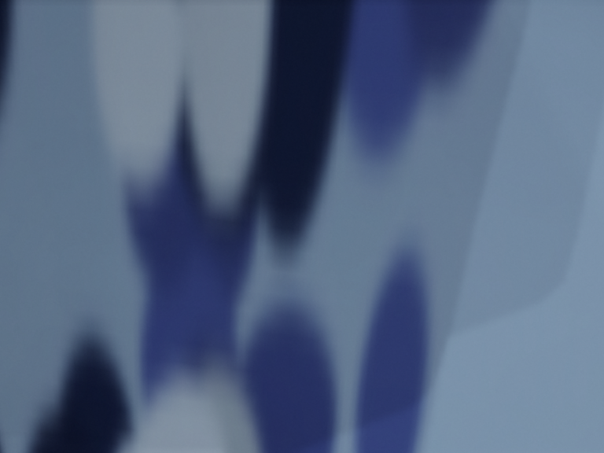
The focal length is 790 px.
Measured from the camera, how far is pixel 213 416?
0.133ft

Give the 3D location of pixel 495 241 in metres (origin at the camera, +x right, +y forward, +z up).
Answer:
(0.009, 0.035, -0.001)

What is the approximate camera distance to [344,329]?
0.037m

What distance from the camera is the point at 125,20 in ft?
0.111

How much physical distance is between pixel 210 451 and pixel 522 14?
0.086 ft

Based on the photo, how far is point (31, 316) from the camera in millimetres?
40

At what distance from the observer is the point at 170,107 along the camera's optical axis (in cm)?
3.5

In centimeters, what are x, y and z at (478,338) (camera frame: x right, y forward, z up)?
(0.8, 3.6, -0.5)

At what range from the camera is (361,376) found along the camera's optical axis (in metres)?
0.038

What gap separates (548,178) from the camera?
0.033 m

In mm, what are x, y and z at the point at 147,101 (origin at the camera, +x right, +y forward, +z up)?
(-7, 35, 5)

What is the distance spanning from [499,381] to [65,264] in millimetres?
21

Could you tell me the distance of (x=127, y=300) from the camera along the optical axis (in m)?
0.039

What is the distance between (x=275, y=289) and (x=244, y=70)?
0.034 ft

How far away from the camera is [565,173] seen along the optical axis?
3.3 cm
